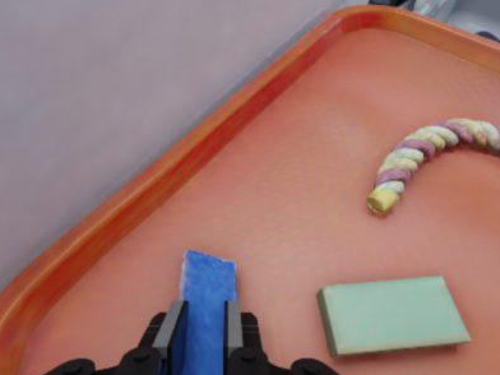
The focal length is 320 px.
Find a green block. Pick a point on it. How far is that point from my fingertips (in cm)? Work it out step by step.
Where the fingertips would meet: pixel (205, 330), depth ≈ 13.6 cm
Green block: pixel (436, 320), depth ≈ 14.5 cm
Forward = object depth - fingertip depth = 14.5 - 13.6 = 0.9 cm
Right of the fingertips ≈ 10.4 cm
Down from the fingertips ≈ 0.0 cm
Straight-line distance = √(forward² + right² + down²) = √(0.9² + 10.4² + 0.0²) = 10.4 cm
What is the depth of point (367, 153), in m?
0.218
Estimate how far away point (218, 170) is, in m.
0.209
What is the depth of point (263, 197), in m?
0.198
